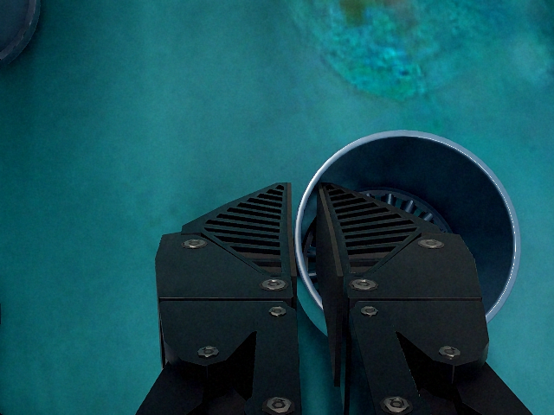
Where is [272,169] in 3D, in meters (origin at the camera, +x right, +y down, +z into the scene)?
(-0.002, -0.014, 0.239)

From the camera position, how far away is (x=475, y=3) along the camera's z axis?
255 mm

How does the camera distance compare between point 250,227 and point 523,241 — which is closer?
point 250,227

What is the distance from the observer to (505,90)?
0.805 ft

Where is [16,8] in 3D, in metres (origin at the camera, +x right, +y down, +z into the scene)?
(-0.095, -0.073, 0.241)

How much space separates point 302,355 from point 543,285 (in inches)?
3.41

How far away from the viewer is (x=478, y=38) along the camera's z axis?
25.1cm

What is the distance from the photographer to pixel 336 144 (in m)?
0.241

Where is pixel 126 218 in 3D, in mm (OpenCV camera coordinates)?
(-54, 4, 235)

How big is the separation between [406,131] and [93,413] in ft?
0.449

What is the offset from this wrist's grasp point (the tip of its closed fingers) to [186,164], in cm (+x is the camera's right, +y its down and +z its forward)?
(-4.1, -2.2, 4.9)

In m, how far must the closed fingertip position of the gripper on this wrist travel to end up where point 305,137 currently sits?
0.061

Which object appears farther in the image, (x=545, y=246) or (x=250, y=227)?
(x=545, y=246)

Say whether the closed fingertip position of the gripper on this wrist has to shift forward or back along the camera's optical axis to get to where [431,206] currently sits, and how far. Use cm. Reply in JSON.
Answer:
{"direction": "forward", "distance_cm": 3.9}

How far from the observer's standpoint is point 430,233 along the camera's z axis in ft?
0.487

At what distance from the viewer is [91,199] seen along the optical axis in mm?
237

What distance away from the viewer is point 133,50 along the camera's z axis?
251 millimetres

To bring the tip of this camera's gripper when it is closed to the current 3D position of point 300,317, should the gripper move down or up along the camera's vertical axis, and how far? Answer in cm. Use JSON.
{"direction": "down", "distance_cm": 3.2}

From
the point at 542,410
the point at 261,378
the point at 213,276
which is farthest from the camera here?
the point at 542,410

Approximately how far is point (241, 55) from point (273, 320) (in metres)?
0.163

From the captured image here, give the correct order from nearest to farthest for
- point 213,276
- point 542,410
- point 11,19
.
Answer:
point 213,276
point 542,410
point 11,19

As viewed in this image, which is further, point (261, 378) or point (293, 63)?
point (293, 63)

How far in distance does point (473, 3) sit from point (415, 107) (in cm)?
5.0

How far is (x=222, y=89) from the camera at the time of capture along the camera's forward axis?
0.809ft

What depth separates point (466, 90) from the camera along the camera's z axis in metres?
0.246

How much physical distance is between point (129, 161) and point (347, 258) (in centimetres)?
12.9

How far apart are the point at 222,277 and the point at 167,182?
0.118 meters
